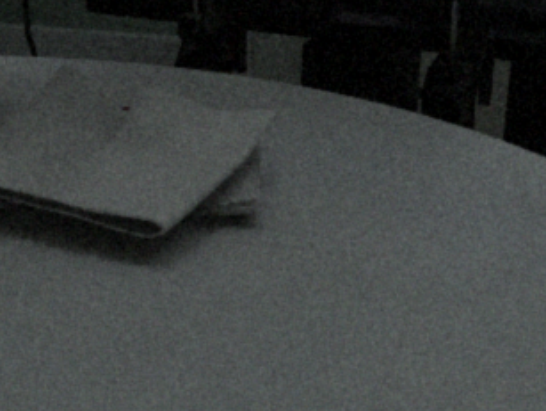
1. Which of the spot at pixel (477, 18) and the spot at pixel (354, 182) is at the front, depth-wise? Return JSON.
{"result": "spot at pixel (354, 182)"}
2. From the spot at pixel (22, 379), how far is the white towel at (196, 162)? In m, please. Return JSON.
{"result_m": 0.197}
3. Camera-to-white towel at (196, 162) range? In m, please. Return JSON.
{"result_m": 0.676}
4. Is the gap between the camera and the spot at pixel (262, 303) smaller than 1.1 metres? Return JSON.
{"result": true}
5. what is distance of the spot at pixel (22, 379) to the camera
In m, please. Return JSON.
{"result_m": 0.514}
